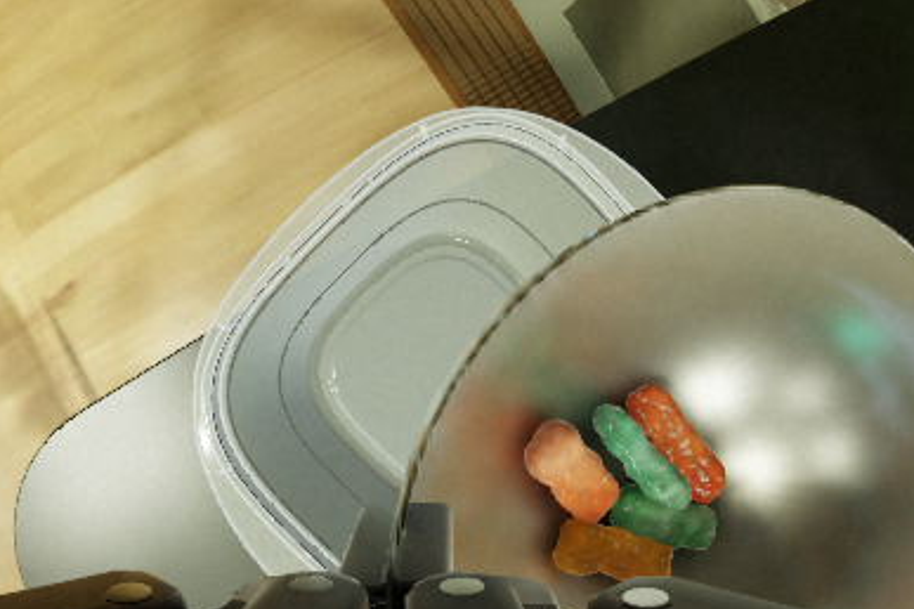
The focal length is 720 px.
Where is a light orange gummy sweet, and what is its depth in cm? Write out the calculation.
Pixel: (586, 477)
Endpoints: (550, 490), (593, 451)
Size in the image = √((593 - 550)² + (490 - 451)²) = 58 px
Real size ≈ 1.3 cm
Depth = focal length · real size / size in the image = 720 · 1.3 / 58 = 16.1 cm
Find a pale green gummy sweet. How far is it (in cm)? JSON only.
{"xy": [664, 485], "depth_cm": 15.7}
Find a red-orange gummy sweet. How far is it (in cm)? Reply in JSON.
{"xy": [650, 402], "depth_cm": 15.7}
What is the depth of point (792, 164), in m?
0.329
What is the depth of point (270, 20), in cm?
99.8
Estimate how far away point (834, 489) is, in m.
0.152
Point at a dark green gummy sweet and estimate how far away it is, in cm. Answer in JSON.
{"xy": [636, 511], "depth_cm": 15.8}
